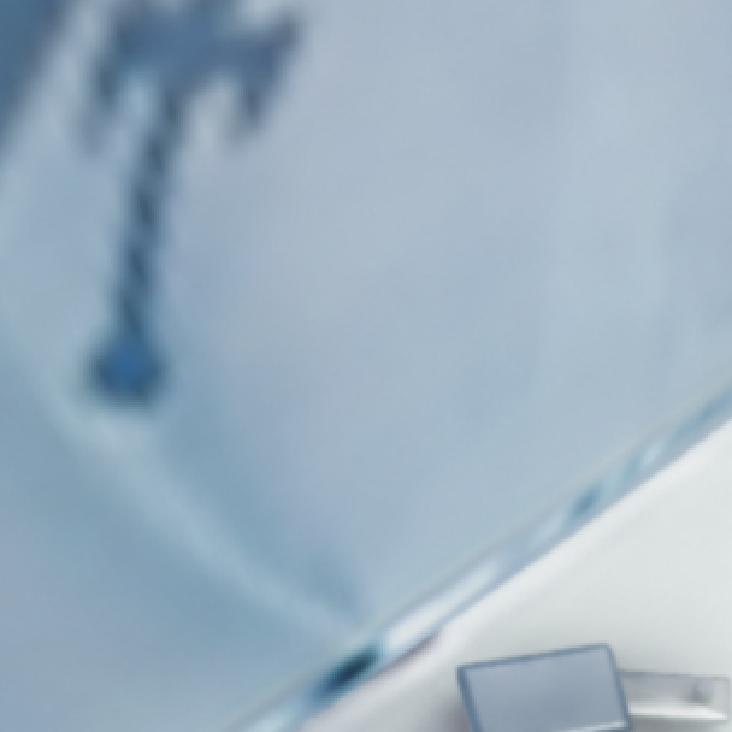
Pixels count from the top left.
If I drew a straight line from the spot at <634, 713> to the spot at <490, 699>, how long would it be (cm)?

2 centimetres

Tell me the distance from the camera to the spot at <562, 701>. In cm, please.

8 centimetres

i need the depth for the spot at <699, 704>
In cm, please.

7 centimetres

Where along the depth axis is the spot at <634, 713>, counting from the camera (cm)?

7 centimetres

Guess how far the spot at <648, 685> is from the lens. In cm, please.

8 centimetres

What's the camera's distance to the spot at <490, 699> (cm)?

8 centimetres

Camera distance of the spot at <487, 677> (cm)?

8 centimetres

